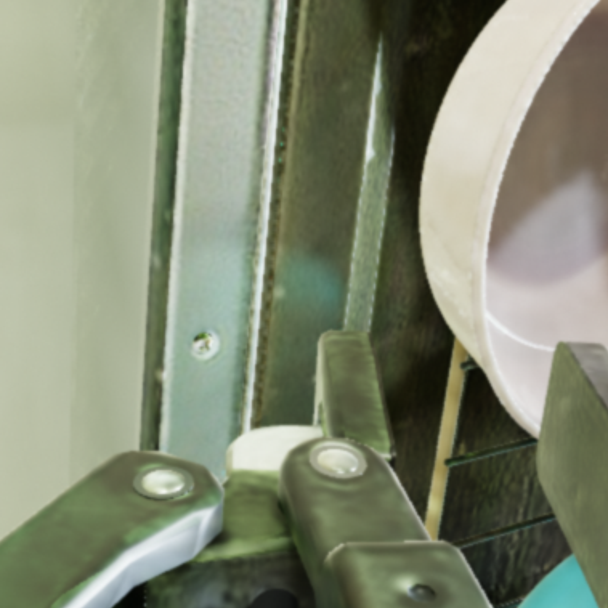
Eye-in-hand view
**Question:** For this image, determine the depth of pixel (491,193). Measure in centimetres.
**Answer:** 21.0 cm

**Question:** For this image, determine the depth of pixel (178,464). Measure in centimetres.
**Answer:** 11.9 cm

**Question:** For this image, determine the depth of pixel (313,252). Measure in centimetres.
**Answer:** 34.2 cm

